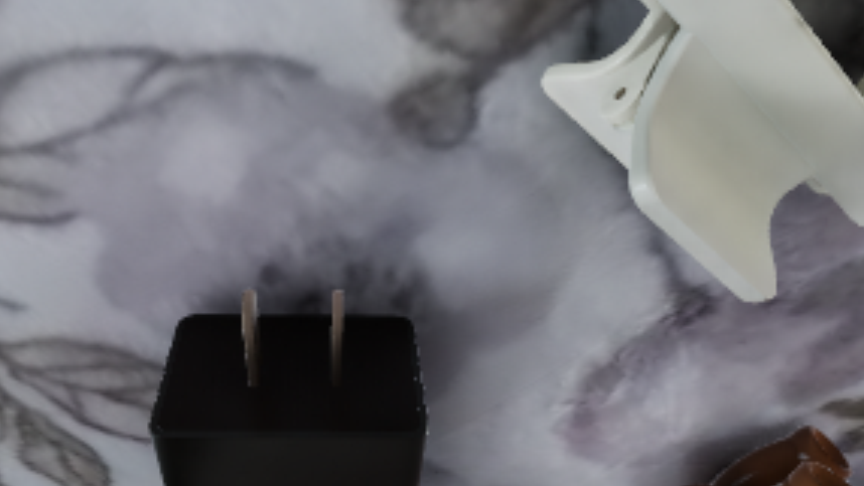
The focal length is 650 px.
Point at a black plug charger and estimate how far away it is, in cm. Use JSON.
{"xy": [276, 396], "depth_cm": 9.8}
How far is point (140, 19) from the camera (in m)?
0.084
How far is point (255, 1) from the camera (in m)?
0.082
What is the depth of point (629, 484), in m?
0.151
